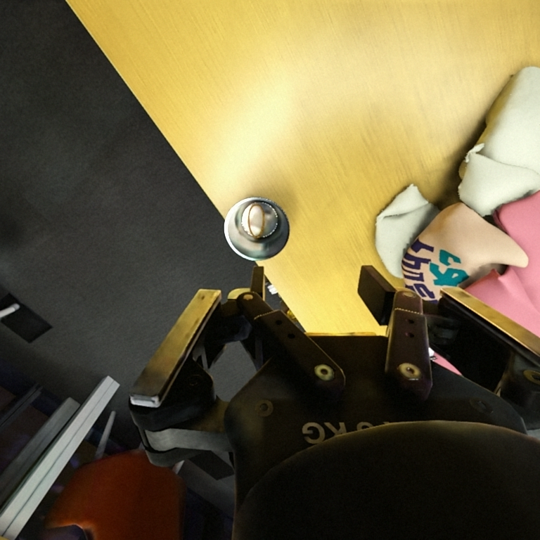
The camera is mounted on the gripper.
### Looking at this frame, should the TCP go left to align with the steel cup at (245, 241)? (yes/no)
yes

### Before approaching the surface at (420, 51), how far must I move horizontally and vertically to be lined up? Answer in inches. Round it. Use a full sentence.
Lining up the fingers on the surface at (420, 51) means moving them 5 inches right and 7 inches up.

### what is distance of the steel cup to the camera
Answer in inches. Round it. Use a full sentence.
From the lens, the steel cup is about 13 inches away.

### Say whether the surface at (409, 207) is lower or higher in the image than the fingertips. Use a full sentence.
In the image, the surface at (409, 207) appears higher than the fingertips.

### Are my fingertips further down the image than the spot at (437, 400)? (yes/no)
No.

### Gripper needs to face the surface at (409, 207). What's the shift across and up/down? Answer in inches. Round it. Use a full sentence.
The gripper is lined up with the surface at (409, 207) once it moves 6 inches right and 1 inch up.

